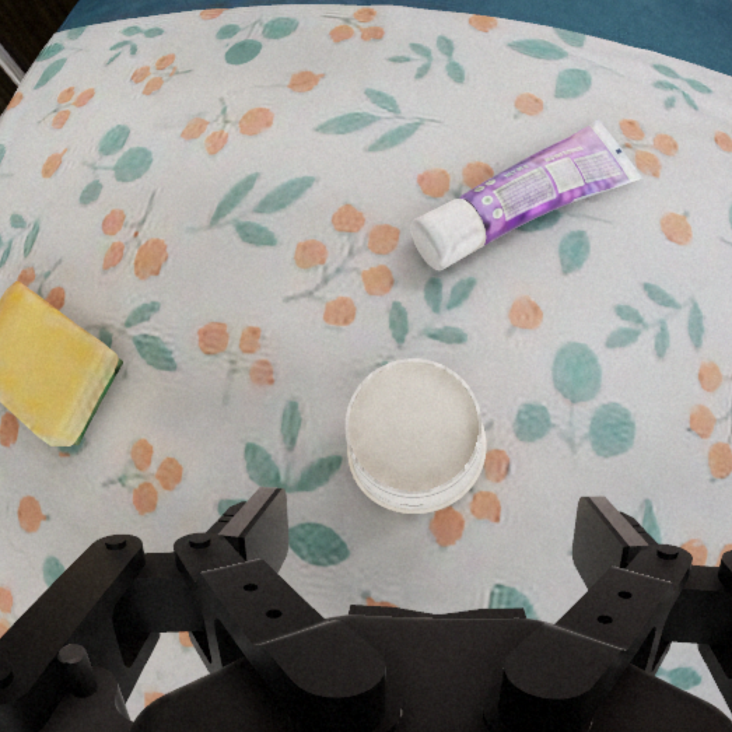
Say the depth of point column 484, row 95. Measure in millimetres.

In camera coordinates, point column 484, row 95 has a depth of 332 mm.

Say the depth of the yellow sponge at column 23, row 354. Measure in millimetres.

In camera coordinates, the yellow sponge at column 23, row 354 has a depth of 289 mm.

Say the depth of the white paper cup at column 420, row 431. Measure in millimetres.

In camera coordinates, the white paper cup at column 420, row 431 has a depth of 200 mm.

